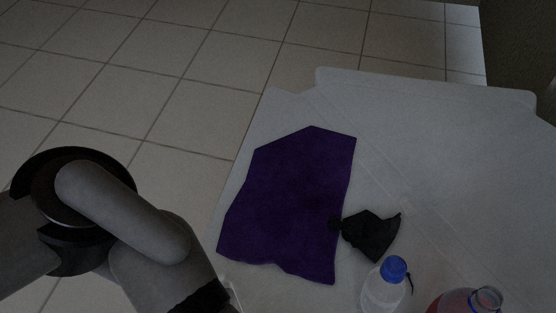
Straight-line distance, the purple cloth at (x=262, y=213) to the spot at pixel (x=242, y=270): 124 millimetres.
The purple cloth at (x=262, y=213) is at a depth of 819 millimetres.
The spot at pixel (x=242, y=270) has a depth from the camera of 746 millimetres.
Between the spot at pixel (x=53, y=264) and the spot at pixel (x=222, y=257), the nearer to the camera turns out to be the spot at pixel (x=53, y=264).
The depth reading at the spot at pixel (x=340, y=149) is 921 millimetres.
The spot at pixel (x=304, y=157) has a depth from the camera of 908 millimetres.
